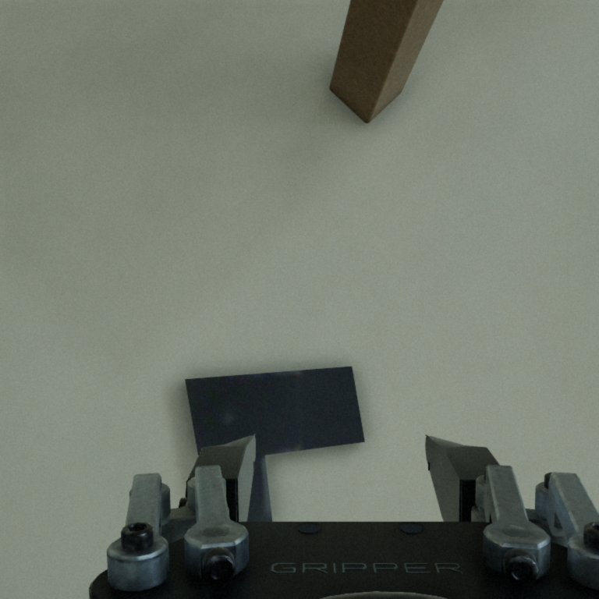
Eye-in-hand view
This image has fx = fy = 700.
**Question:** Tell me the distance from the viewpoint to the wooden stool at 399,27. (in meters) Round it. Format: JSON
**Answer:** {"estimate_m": 0.35}

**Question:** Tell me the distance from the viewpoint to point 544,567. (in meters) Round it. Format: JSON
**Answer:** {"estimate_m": 0.12}

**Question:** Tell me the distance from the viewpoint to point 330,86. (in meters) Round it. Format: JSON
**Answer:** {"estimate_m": 0.45}

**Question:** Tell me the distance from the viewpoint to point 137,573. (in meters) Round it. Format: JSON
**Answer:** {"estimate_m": 0.11}

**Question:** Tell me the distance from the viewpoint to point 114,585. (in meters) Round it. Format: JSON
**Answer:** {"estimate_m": 0.11}

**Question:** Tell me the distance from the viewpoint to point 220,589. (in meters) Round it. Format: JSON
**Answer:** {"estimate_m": 0.11}

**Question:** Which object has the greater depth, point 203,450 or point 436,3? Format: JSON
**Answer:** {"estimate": "point 436,3"}

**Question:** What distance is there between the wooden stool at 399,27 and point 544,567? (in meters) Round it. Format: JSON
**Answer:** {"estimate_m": 0.30}

